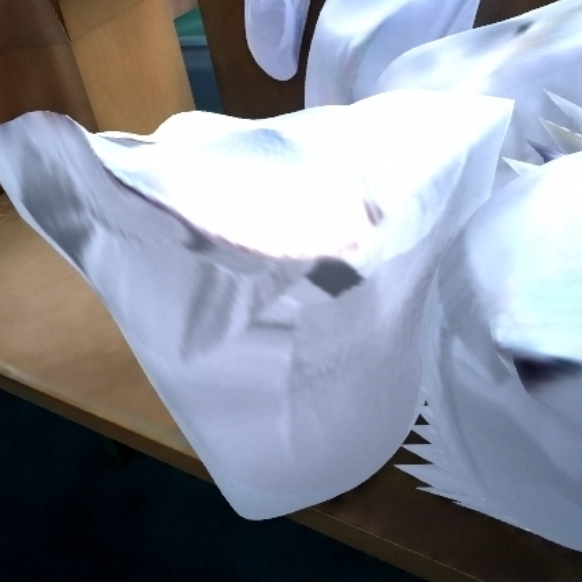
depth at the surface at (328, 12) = 56 centimetres
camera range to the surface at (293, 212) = 30 centimetres
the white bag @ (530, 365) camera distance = 25 centimetres
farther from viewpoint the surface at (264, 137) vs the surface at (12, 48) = the surface at (12, 48)
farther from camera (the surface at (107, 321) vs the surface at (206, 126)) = the surface at (107, 321)
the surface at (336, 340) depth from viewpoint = 34 centimetres
